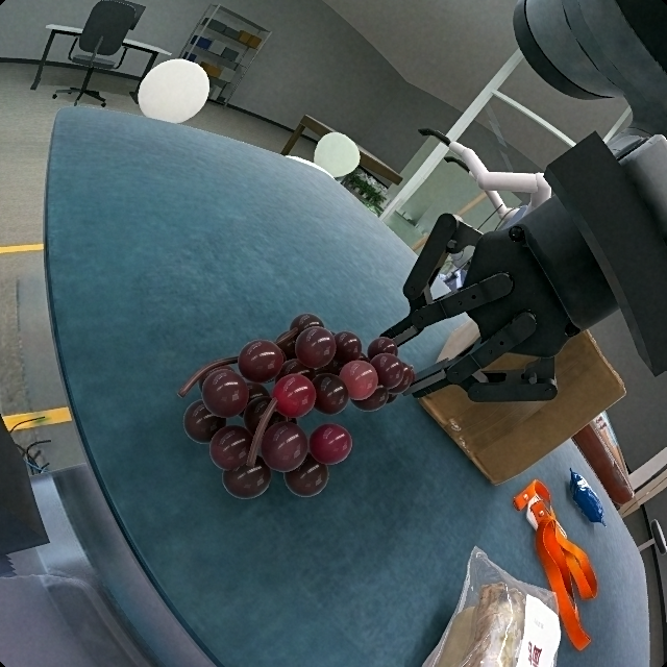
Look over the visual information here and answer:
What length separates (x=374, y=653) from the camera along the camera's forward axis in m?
0.106

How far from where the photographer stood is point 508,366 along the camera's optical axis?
236mm

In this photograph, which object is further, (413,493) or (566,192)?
(413,493)

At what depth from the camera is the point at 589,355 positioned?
19.6 cm

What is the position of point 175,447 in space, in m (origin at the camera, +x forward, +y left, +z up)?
(0.138, 0.077, -0.056)

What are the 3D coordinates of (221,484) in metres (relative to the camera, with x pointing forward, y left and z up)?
(0.139, 0.055, -0.074)

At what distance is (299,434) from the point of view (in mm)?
118

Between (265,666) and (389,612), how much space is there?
0.077m

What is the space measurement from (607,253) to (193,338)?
21.7 cm

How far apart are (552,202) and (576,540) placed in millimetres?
441

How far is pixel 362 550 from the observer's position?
15.3 centimetres

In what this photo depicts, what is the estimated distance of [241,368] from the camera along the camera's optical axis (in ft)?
0.414

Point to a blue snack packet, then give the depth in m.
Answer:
(588, 497), 0.334 m

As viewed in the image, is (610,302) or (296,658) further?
(610,302)

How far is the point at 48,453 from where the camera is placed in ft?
1.838

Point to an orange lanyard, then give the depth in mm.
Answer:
(557, 560), 226 mm

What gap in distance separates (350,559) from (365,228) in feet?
1.897

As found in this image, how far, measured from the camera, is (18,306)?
0.715 metres

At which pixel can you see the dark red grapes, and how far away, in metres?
(249, 474), 0.112 metres
